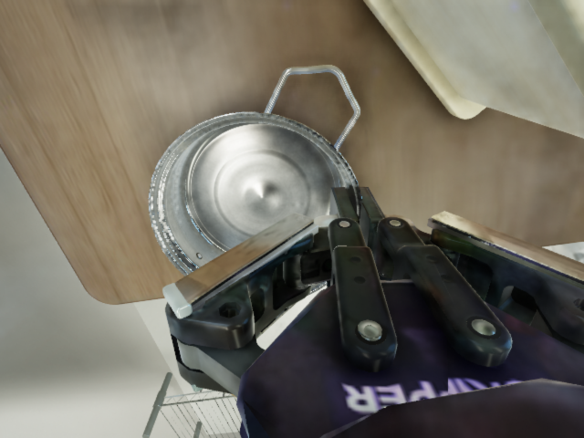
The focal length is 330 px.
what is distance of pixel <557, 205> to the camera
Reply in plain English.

The depth of pixel <557, 205> is 7.5 inches.

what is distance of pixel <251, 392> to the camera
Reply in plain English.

The depth of pixel <251, 392> is 2.7 inches.

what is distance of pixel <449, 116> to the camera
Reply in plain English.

The depth of pixel <449, 116> is 6.6 inches.

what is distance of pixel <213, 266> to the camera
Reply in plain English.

The depth of pixel <213, 266> is 3.7 inches.

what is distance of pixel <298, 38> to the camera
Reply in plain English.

The depth of pixel <298, 38> is 5.9 inches.

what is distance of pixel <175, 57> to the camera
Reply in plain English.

The depth of pixel <175, 57> is 6.1 inches.

